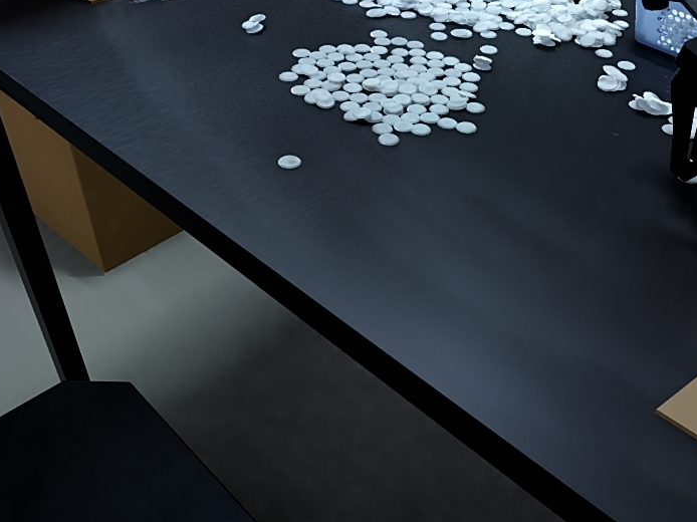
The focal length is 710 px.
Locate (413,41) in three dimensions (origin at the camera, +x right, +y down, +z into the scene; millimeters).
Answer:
(60, -204, 653)

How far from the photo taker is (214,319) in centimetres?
140.1

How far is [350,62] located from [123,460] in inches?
22.16

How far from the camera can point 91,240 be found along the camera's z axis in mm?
1449

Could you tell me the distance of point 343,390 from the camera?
127.6 cm

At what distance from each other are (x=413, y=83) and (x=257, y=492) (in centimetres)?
77.1

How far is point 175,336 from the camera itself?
1367mm

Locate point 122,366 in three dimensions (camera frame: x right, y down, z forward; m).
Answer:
(-0.408, 0.191, 1.311)

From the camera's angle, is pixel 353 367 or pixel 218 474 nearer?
pixel 218 474

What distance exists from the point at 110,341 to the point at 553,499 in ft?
3.804

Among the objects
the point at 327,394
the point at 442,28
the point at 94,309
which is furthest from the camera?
the point at 94,309

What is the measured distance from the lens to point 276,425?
48.08 inches

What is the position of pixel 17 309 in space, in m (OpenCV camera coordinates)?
(-0.639, 0.094, 1.413)

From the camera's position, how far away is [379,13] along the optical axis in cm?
69.2

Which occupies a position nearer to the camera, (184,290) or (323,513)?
(323,513)

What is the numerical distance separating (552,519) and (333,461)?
1.169 feet

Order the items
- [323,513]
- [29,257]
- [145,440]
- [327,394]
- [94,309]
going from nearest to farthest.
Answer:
[145,440] < [29,257] < [323,513] < [327,394] < [94,309]

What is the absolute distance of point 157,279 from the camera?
4.865 feet

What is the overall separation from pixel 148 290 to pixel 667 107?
1.127 metres

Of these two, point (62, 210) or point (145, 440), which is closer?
point (145, 440)

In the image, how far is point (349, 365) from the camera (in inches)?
51.95

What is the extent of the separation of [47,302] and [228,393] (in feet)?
1.157

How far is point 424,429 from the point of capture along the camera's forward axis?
1218mm
